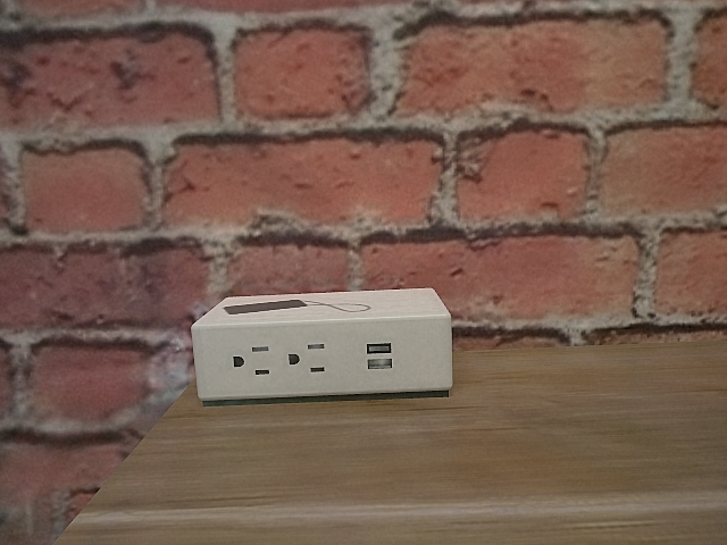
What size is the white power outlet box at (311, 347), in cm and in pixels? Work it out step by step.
True span ≈ 13.9 cm
Endpoints: (193, 352), (451, 342)
Span in pixels = sqrt((451 - 193)^2 + (352 - 342)^2) = 258 px
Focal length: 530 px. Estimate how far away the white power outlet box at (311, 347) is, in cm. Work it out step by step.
Distance = focal length * true span / span in pixels = 530 * 13.9 / 258 = 28.6 cm
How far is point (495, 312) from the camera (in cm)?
37.5
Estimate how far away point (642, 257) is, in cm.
36.2
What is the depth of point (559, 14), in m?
0.341
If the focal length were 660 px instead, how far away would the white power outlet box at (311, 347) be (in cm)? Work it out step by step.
Distance = focal length * true span / span in pixels = 660 * 13.9 / 258 = 35.6 cm
